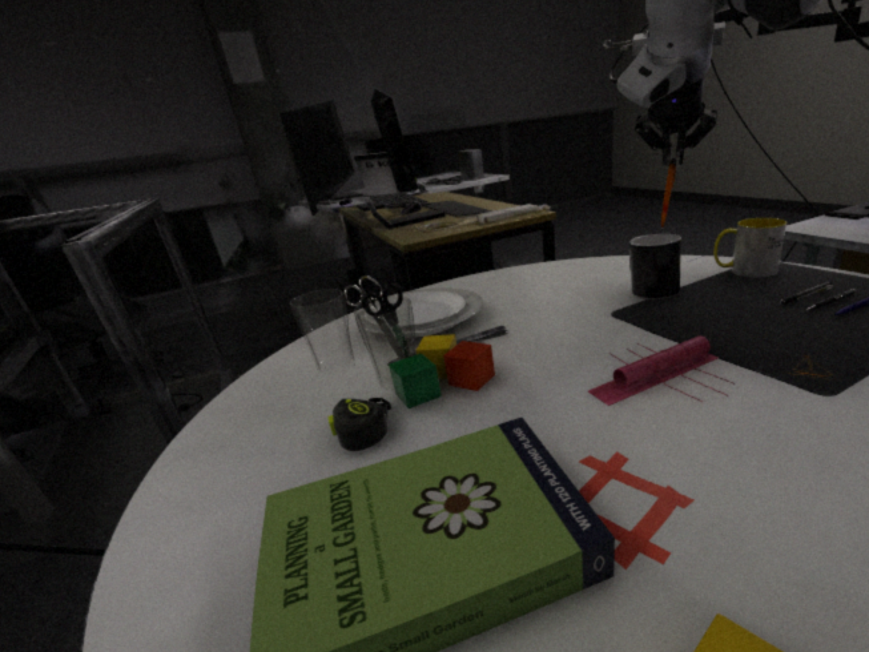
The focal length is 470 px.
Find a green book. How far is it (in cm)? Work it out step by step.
Pixel: (385, 559)
Edge pixels: (253, 615), (571, 481)
Span in pixels = sqrt((571 - 253)**2 + (615 - 481)**2) = 345 px
Physical span ~ 25.4 cm
Distance = focal length * physical span / span in pixels = 470 * 25.4 / 345 = 34.6 cm
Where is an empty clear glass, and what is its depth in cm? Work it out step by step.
Pixel: (330, 309)
Edge pixels: (313, 291), (341, 373)
Span in pixels = sqrt((341 - 313)**2 + (373 - 291)**2) = 87 px
Physical span ~ 13.6 cm
Distance = focal length * physical span / span in pixels = 470 * 13.6 / 87 = 73.5 cm
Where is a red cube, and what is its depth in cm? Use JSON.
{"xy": [470, 370], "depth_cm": 63.3}
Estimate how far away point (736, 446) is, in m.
0.490
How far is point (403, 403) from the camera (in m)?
0.639
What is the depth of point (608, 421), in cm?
55.3
